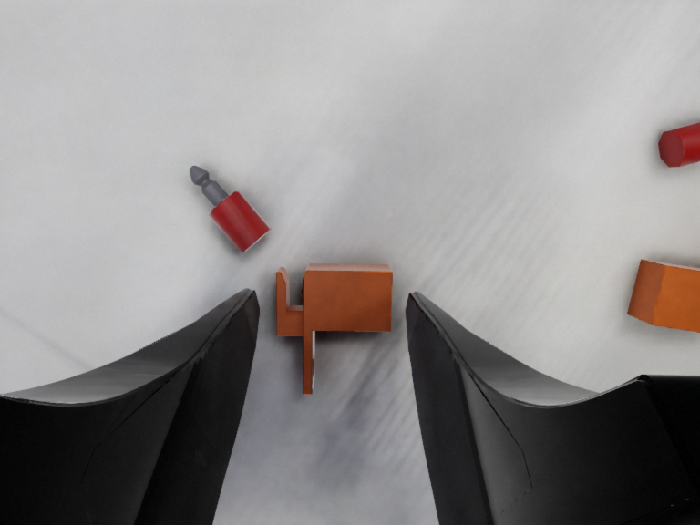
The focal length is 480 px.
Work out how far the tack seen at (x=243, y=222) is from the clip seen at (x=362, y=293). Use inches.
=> 1.7
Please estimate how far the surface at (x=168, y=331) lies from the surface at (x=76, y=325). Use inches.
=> 1.3
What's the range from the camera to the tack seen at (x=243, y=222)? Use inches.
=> 6.0
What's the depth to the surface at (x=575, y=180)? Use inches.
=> 6.5
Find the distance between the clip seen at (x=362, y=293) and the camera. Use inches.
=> 6.1
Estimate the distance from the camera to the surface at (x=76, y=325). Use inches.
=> 6.7
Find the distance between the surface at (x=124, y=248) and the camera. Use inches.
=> 6.6
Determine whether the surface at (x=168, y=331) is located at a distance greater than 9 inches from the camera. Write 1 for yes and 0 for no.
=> 0
